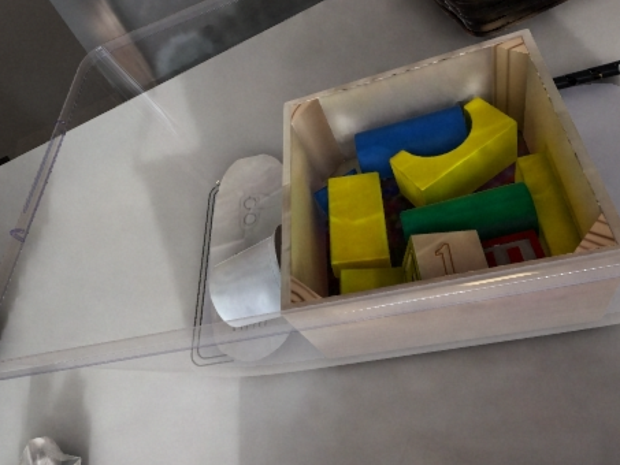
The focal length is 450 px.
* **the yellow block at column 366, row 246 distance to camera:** 223 millimetres
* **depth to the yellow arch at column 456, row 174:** 228 millimetres
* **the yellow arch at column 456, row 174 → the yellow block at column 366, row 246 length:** 60 millimetres
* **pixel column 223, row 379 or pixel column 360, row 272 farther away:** pixel column 223, row 379
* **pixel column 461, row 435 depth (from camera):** 197 millimetres
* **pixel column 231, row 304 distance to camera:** 227 millimetres
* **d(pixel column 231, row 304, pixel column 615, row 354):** 179 millimetres
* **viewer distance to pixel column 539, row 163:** 217 millimetres
